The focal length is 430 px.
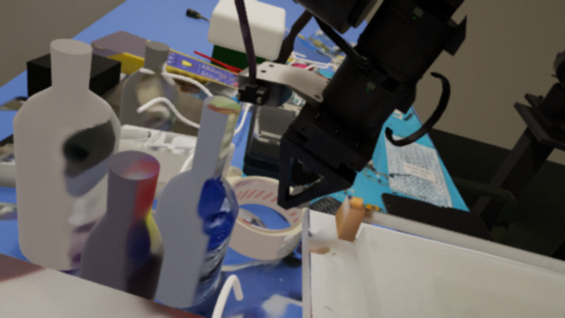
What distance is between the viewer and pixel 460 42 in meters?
0.305

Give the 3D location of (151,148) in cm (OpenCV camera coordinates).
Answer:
(-12.1, -0.9, 39.8)

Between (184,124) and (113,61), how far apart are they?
0.135 metres

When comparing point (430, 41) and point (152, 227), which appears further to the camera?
point (430, 41)

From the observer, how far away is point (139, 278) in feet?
0.750

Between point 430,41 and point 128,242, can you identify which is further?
point 430,41

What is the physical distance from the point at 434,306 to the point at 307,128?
14.8 cm

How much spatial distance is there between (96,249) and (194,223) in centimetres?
8.2

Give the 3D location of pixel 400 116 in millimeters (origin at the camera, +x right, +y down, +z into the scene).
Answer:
(221, -80, 812)

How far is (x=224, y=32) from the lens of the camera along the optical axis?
2.221ft

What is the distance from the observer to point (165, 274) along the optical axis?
32.3cm

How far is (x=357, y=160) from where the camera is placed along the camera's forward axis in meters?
0.324

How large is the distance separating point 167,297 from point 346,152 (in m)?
0.177

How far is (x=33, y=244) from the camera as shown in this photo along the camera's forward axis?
1.060 feet

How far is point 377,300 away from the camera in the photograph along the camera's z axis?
10.22 inches

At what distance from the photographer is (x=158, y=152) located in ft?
1.316

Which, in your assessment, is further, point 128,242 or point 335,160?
point 335,160
